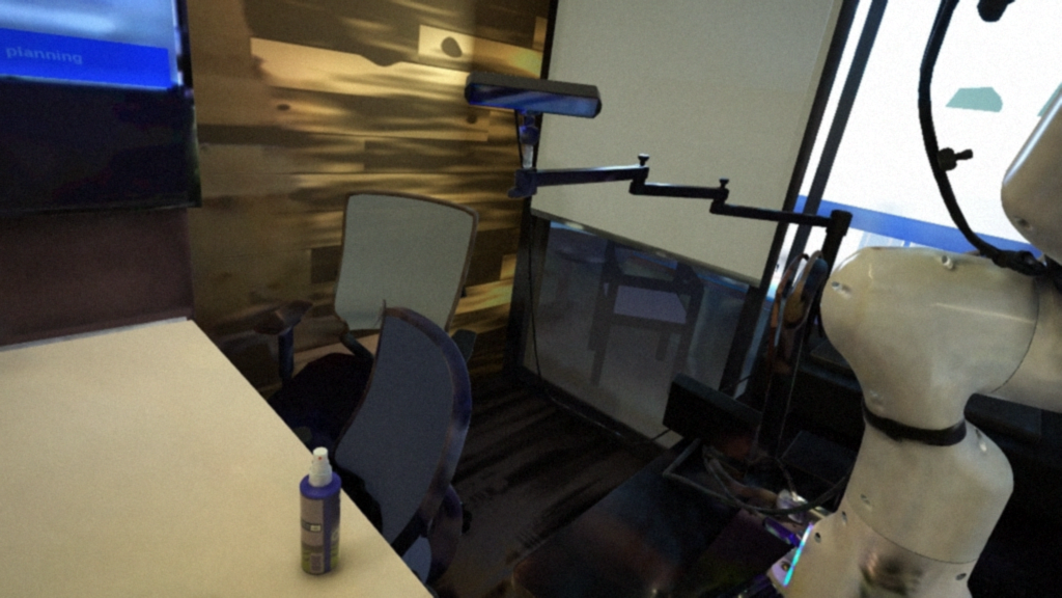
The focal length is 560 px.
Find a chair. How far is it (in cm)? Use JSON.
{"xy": [414, 392], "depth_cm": 122.2}
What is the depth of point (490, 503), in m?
2.009
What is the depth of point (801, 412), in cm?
105.6
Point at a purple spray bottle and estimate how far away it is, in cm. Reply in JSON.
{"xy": [322, 558], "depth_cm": 74.1}
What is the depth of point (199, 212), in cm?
162.3
